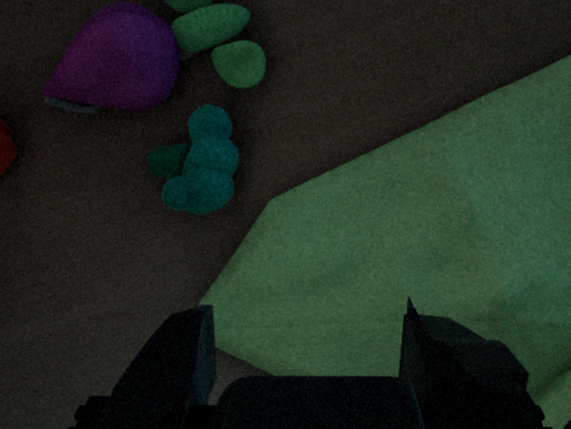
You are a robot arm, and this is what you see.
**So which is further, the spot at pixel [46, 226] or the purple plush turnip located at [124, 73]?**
spot at pixel [46, 226]

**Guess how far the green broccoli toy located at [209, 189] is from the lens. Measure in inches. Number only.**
10.9

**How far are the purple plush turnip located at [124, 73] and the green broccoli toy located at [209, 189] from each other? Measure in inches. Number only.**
2.8

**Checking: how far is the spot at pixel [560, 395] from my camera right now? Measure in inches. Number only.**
10.5

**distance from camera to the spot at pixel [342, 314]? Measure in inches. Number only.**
11.1

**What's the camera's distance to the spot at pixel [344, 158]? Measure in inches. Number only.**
12.1

